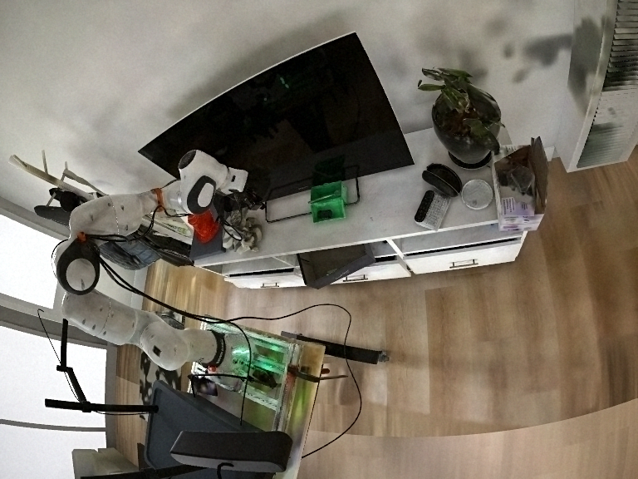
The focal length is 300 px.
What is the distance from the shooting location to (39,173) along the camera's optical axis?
35.61 inches

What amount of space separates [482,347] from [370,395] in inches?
24.87

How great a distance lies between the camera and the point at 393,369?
1.42 meters

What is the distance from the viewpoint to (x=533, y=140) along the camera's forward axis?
26.72 inches

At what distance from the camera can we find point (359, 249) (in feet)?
4.31

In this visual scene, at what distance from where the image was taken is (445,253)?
1.14 m

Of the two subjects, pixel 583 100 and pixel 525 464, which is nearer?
pixel 583 100

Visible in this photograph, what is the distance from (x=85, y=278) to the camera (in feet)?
1.54

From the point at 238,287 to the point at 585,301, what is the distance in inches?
87.00

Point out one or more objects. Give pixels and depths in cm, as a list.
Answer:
- printed cardboard box (515, 176): 76.4 cm
- potted plant (459, 125): 79.9 cm
- dark grey flat case (218, 248): 141.9 cm
- black television (314, 93): 78.6 cm

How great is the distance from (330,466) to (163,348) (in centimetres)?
132.4

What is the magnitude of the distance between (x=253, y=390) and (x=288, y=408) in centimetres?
14.3

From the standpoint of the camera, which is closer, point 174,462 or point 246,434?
point 246,434

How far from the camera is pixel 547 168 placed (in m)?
0.58

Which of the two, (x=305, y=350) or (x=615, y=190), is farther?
(x=615, y=190)

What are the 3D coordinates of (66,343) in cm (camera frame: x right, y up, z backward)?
(-102.8, -42.4, -84.1)

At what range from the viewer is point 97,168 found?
1.41 meters

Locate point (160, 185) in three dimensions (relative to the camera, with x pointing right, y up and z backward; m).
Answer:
(-0.978, 0.336, -1.632)
